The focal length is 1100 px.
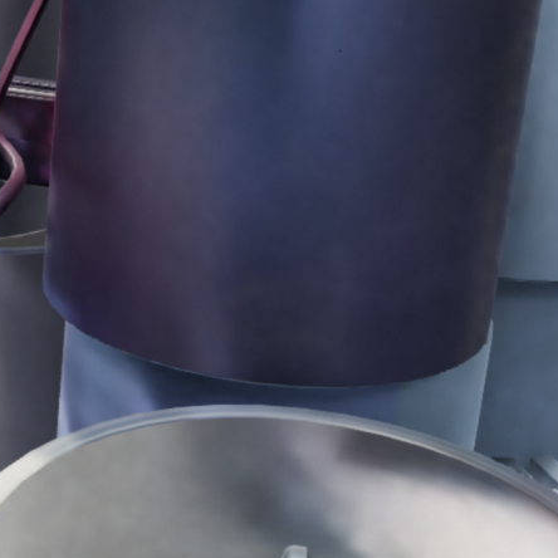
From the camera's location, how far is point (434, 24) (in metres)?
0.11

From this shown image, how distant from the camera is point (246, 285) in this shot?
11.3cm

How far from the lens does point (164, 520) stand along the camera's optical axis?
0.11 m

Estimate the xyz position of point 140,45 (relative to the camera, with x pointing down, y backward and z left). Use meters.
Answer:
(-0.024, -0.110, 0.014)

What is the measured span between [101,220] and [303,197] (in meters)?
0.02

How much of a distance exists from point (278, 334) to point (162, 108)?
1.03 inches

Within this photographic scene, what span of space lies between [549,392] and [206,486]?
0.08 metres

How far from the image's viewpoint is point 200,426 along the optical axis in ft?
0.36

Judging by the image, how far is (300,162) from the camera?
0.357 ft

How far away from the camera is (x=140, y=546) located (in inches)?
4.30

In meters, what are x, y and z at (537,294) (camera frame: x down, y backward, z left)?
(0.002, -0.167, -0.038)

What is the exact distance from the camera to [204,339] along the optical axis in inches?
4.54

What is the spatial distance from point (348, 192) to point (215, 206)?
0.01 m

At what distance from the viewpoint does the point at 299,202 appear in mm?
110
